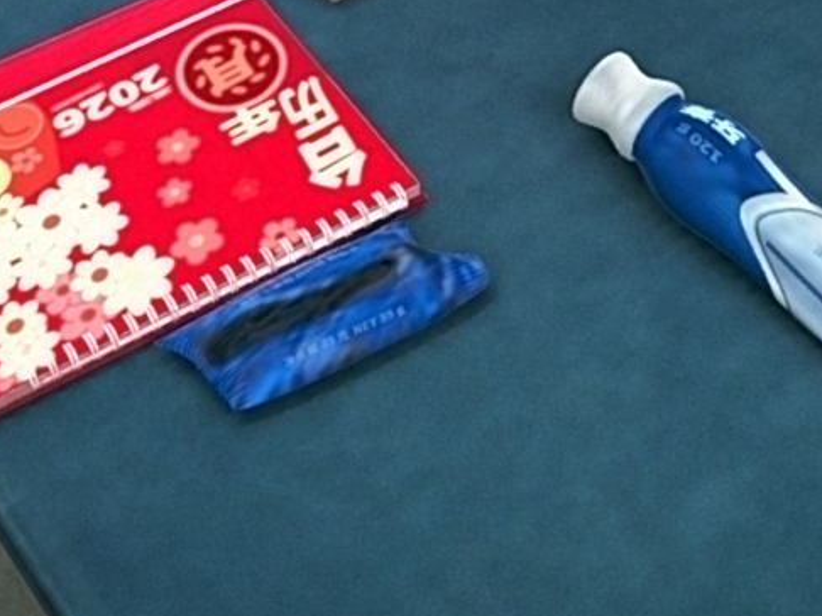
| longest extent of the blue packet | 10.9 cm |
| range to the blue packet | 70.3 cm |
| the blue packet seen at (357,313)–the red desk calendar seen at (154,229) distance | 9.7 cm |
| measured depth of the red desk calendar | 74.8 cm |
